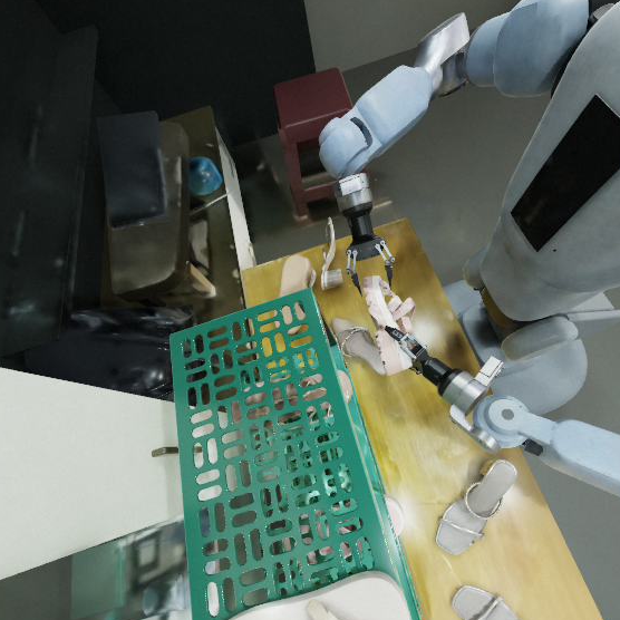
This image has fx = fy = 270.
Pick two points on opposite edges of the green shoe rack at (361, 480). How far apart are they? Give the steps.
True size ~ 31.7 cm
Edge pixels: (186, 552), (385, 493)
Size in the image = sqrt((385 - 186)**2 + (552 - 493)**2) = 208 px
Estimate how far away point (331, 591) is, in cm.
29.0
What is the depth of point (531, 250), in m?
0.392
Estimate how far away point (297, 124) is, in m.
1.181
